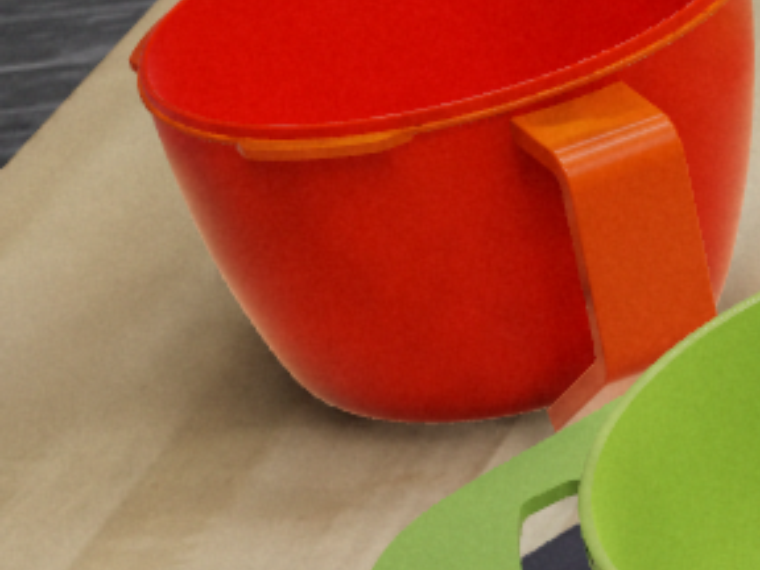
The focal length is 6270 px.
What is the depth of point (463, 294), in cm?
131.1
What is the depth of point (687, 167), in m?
1.28
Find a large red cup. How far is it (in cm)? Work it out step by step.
Position in the image: (576, 175)
Opposite edges: (163, 151), (748, 151)
Apparent size = 748 - 163 = 585 px
Actual size ≈ 12.4 cm
Distance = focal length × actual size / apparent size = 6270 × 12.4 / 585 = 132.9 cm
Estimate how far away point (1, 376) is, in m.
1.41
